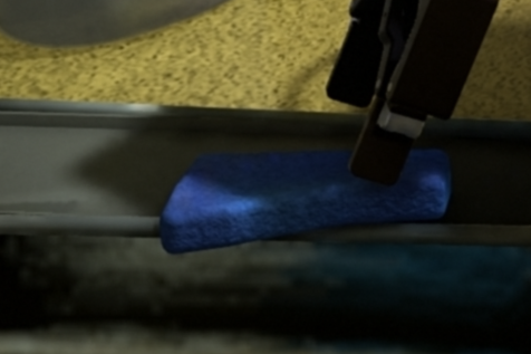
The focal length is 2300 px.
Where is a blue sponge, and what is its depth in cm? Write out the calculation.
Pixel: (210, 219)
Endpoints: (164, 207), (450, 168)
Size in the image = √((450 − 164)² + (207 − 168)²) = 289 px
Real size ≈ 13.1 cm
Depth = focal length × real size / size in the image = 2300 × 13.1 / 289 = 104.3 cm
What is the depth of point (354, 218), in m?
1.030
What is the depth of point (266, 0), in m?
1.227
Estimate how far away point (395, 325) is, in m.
1.175
